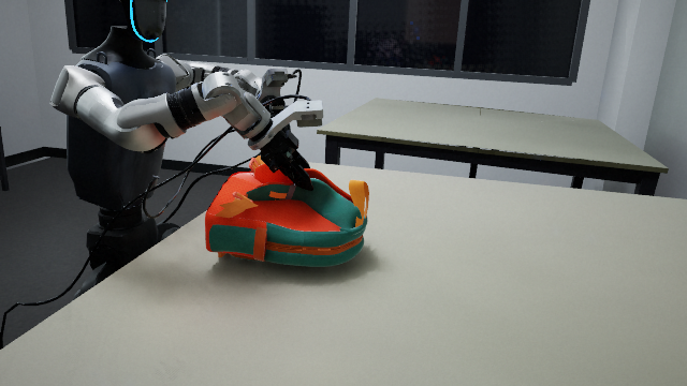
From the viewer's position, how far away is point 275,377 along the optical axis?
607 mm

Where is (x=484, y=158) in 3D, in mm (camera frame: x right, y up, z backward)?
(518, 128, -1941)

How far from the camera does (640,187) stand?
1862 mm

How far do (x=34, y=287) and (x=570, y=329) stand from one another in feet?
7.716

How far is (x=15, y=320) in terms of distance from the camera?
2.100 meters

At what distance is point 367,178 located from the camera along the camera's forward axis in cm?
146.7

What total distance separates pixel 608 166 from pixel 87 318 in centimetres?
172.8

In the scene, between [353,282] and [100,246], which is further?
[100,246]

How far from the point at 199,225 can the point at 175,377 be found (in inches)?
19.32

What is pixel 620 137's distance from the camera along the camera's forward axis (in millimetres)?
2359

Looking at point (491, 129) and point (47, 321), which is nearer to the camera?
point (47, 321)

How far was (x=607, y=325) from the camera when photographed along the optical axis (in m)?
0.759

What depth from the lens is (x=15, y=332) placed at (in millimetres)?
2015

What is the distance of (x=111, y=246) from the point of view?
43.58 inches

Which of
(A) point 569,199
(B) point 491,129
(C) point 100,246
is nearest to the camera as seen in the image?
(C) point 100,246

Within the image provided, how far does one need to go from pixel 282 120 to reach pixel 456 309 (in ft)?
1.294

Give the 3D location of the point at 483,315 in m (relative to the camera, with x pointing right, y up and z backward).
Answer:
(0.204, -0.179, -0.768)

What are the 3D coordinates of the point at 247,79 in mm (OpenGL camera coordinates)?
(-236, 278, -1297)

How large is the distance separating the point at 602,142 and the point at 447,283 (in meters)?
1.676

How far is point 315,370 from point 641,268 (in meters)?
0.671

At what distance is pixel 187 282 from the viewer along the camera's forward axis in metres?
0.821

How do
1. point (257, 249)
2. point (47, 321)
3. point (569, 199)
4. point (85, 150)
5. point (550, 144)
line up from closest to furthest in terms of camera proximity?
point (47, 321)
point (257, 249)
point (85, 150)
point (569, 199)
point (550, 144)

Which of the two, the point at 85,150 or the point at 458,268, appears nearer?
the point at 458,268
